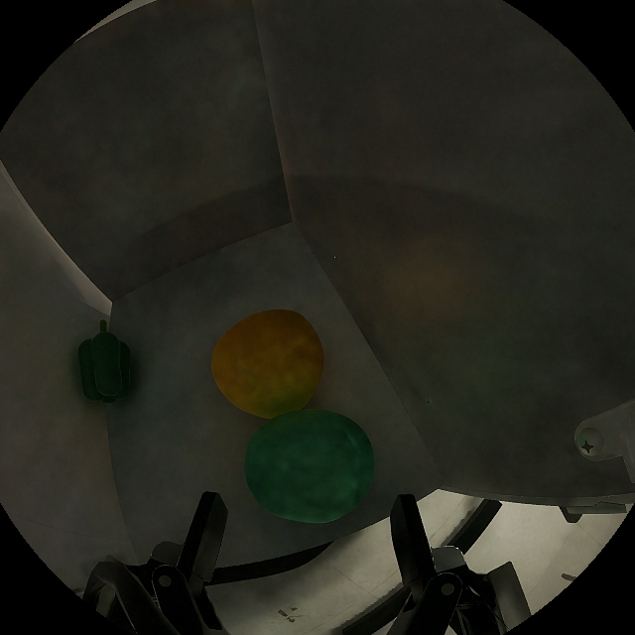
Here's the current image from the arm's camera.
hey which is further back, the pepper at 107,371 or the yellow ball at 259,354 pepper
I need the actual distance from the yellow ball at 259,354 to the green ball at 280,465, not the on-screen one. Measure in mm. 52
For this photo, is the spot at 141,501 or the green ball at 280,465 closer to the camera? green ball at 280,465
Who's farther from the camera here, the spot at 176,258 or the spot at 391,262? spot at 176,258
Which has the larger distance to the camera, the spot at 159,507 or the spot at 594,249? spot at 159,507
Is the camera more than 60 mm away from the spot at 240,539? yes
